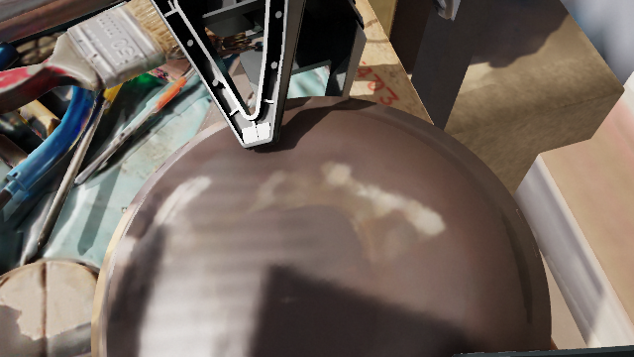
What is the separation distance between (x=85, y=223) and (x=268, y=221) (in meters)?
0.140

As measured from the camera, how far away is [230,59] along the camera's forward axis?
396 millimetres

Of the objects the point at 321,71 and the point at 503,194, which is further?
the point at 321,71

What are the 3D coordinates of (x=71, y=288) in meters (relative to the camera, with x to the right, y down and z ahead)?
(-0.119, 0.053, 0.289)

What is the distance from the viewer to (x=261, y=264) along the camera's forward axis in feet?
0.721

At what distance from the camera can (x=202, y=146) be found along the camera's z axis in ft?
0.822

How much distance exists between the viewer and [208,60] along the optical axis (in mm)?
245

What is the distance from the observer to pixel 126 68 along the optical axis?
337 mm

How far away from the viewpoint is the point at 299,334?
8.23 inches

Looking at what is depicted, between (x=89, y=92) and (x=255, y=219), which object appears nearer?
(x=255, y=219)

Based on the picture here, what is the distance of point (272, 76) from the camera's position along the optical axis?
23.5 cm

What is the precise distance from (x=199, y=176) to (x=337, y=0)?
0.111 meters

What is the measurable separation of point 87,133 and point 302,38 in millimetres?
131

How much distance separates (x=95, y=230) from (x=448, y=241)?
19.2cm

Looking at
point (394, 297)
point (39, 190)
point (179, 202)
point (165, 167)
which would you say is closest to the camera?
point (394, 297)

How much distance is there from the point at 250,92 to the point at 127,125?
0.251 feet

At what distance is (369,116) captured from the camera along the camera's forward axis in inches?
9.75

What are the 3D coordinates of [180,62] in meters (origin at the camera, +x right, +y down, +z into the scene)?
(-0.086, -0.073, 0.376)

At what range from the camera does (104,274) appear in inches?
10.03

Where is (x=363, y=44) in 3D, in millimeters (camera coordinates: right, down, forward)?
(24, -71, 314)

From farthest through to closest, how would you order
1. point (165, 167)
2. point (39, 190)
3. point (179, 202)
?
point (39, 190), point (165, 167), point (179, 202)

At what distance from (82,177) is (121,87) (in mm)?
74

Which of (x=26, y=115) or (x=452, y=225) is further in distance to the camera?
(x=26, y=115)
